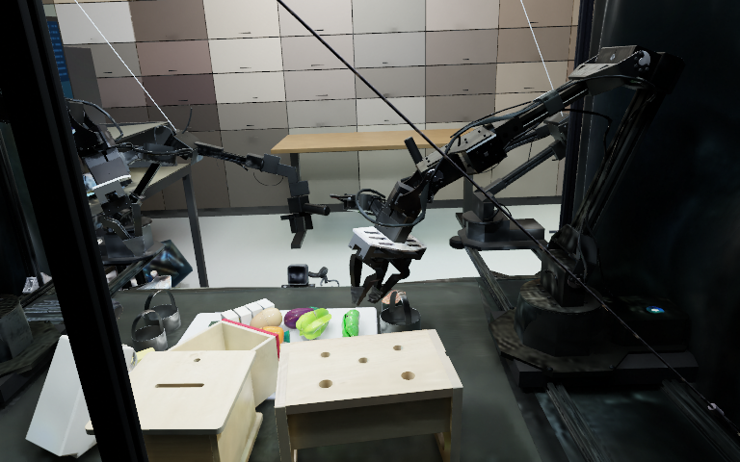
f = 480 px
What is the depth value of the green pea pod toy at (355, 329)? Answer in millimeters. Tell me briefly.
About 848 mm.
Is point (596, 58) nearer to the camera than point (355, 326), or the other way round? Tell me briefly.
Point (596, 58), I think.
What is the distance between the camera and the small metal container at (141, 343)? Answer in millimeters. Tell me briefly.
Around 839 mm.
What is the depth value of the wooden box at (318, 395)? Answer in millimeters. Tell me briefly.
Estimated at 531 mm.
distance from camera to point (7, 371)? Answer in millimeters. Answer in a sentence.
Its depth is about 740 mm.
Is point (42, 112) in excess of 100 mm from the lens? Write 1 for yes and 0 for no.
1
